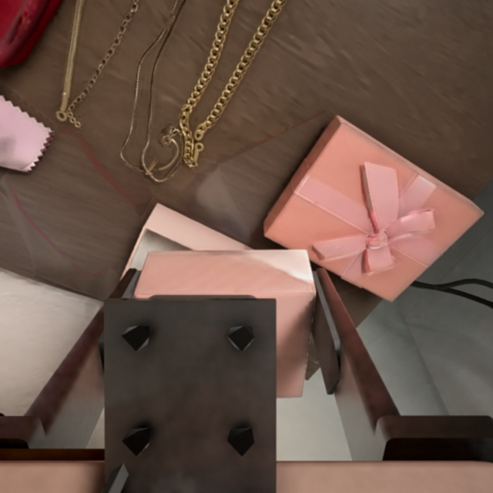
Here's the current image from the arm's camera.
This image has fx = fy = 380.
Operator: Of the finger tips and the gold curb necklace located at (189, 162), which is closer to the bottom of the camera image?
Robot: The finger tips
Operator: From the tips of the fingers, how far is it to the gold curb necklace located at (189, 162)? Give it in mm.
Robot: 80 mm
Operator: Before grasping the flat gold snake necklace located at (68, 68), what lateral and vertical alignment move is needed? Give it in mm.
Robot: Left: 80 mm; up: 94 mm
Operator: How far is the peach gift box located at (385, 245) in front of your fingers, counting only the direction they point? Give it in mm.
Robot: 35 mm
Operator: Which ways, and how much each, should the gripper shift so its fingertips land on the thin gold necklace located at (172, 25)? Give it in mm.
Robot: Left: 26 mm; up: 113 mm; forward: 55 mm
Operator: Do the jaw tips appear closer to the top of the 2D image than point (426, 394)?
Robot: Yes
